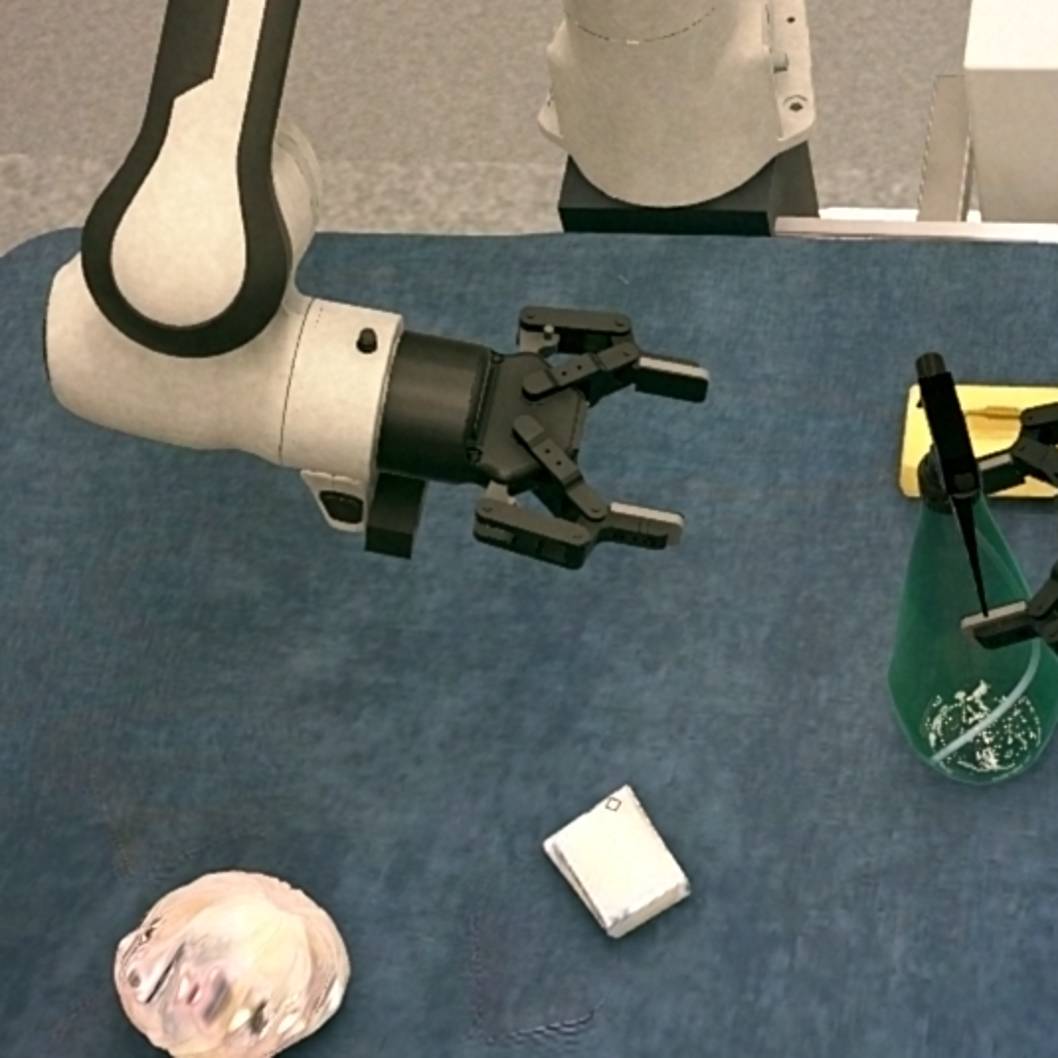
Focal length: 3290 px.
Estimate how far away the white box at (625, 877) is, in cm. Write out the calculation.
Real span ~ 7.2 cm
Edge pixels: (584, 815), (652, 917)
Span in pixels = sqrt((652 - 584)**2 + (917 - 815)**2) = 123 px
Distance from the camera = focal length * real span / span in pixels = 3290 * 7.2 / 123 = 192.6 cm
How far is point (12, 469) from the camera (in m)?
2.10
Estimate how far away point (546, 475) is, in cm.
168.3
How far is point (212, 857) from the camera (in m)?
1.90
